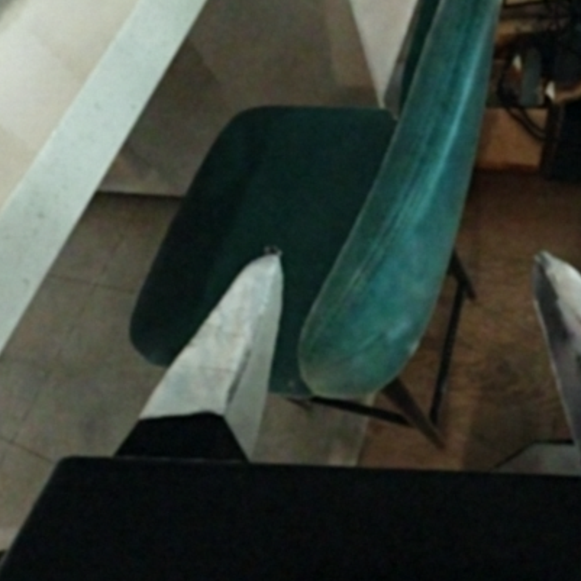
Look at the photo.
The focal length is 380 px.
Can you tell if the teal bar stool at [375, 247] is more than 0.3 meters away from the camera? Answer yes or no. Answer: No
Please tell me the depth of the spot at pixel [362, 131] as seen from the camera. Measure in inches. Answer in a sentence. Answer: Relative to the camera, the spot at pixel [362, 131] sits at a depth of 19.8 inches.
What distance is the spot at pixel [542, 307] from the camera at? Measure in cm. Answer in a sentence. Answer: From where the picture was taken, the spot at pixel [542, 307] is about 10.0 centimeters away.
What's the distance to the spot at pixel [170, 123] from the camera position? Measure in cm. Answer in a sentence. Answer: From the viewpoint of this photo, the spot at pixel [170, 123] is 109.3 centimeters away.
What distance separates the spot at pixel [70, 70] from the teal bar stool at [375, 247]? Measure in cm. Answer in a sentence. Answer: As the crow flies, the spot at pixel [70, 70] to the teal bar stool at [375, 247] is 29.3 centimeters.
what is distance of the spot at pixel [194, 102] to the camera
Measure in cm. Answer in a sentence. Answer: The spot at pixel [194, 102] sits 97.2 centimeters from the camera.
